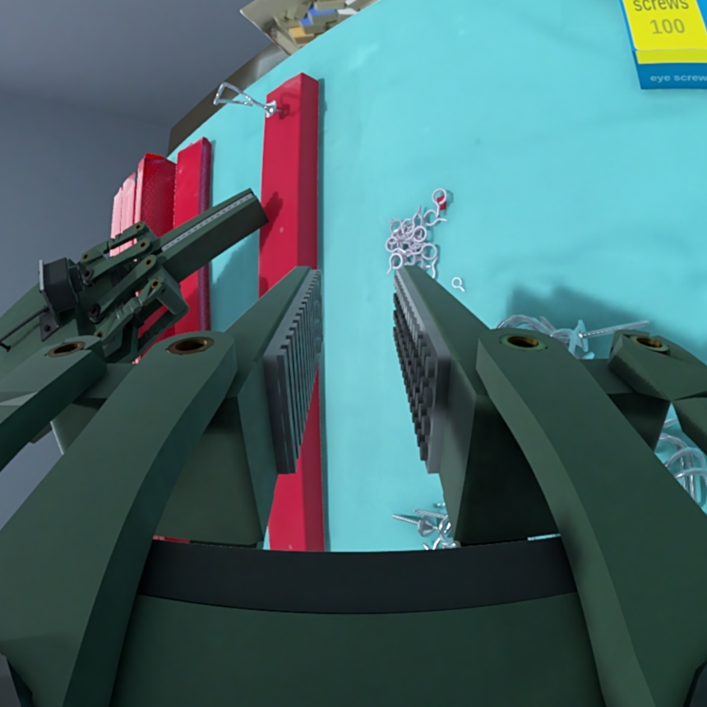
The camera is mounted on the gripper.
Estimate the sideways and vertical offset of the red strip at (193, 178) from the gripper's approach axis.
It's 150mm to the left and 53mm up.

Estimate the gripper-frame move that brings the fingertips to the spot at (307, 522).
Go 32mm to the left, 158mm down and 72mm forward.

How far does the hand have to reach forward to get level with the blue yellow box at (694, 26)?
9mm more.

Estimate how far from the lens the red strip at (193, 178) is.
342mm, roughly.

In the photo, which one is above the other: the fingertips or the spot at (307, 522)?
The fingertips appear above the spot at (307, 522) in the photo.

